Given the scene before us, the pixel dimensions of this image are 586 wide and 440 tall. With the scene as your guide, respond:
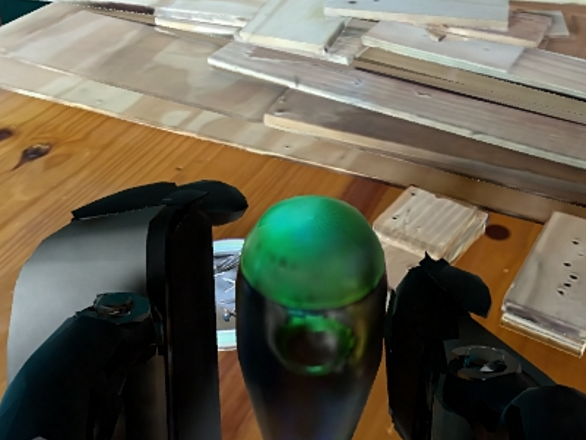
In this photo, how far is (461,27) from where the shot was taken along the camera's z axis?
2.195 feet

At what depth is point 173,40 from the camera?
2.649ft

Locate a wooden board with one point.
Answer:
(539, 130)

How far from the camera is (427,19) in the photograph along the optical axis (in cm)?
67.4

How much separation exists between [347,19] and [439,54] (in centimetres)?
11.3

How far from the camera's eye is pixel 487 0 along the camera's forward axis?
2.262ft

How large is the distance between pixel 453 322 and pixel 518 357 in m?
0.012

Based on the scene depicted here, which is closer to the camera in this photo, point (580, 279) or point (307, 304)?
point (307, 304)

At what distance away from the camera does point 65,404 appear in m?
0.071

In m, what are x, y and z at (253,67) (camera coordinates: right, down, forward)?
(-0.038, -0.146, 0.708)

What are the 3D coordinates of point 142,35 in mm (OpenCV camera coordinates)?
(-166, -204, 818)

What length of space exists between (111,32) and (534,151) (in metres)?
0.485

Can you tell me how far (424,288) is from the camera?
134mm

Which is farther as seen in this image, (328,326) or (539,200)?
(539,200)

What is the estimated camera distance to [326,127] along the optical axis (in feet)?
2.078

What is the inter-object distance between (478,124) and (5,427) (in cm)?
58.3

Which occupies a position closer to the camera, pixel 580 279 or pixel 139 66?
pixel 580 279

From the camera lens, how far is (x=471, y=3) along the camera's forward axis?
0.686 meters
